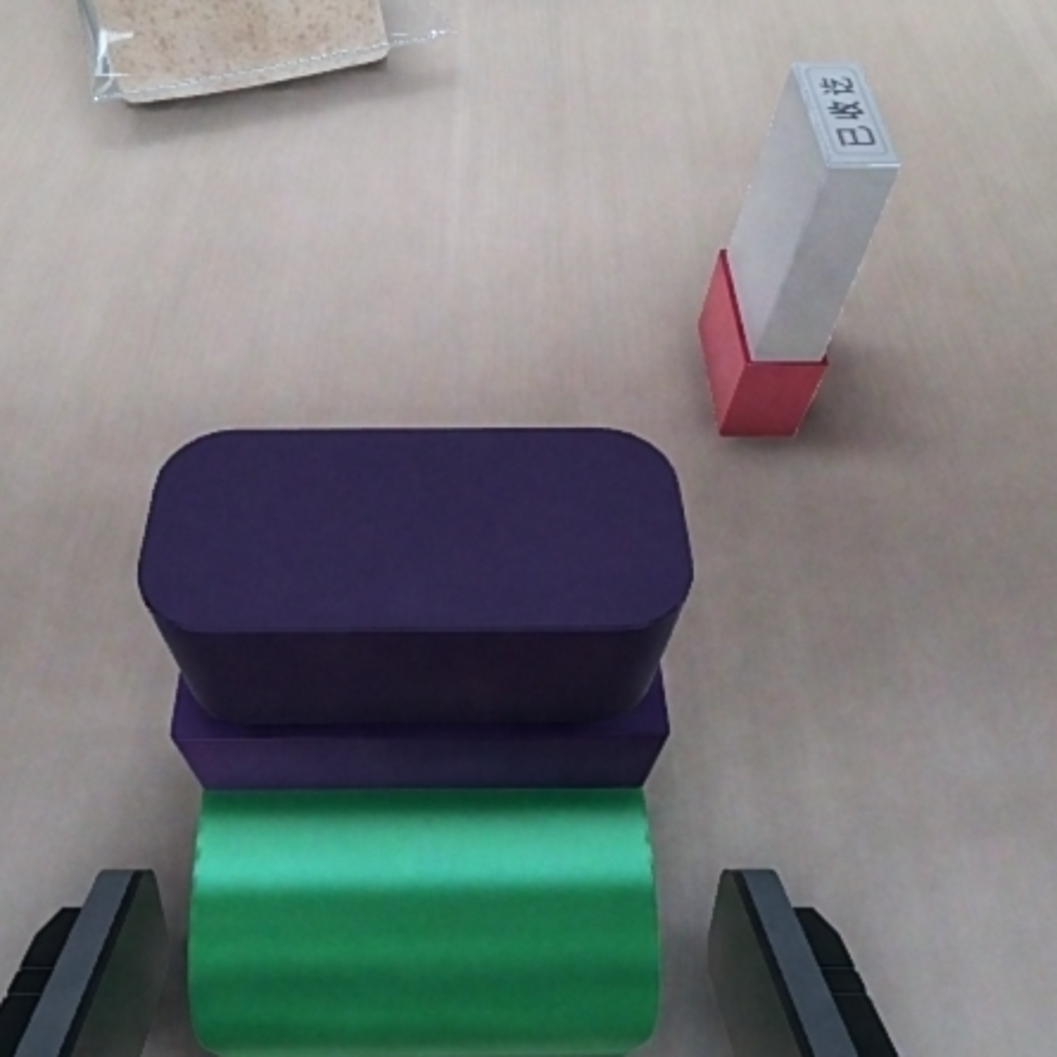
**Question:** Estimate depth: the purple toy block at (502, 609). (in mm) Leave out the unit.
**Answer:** 94

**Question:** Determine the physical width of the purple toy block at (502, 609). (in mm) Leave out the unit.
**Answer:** 55

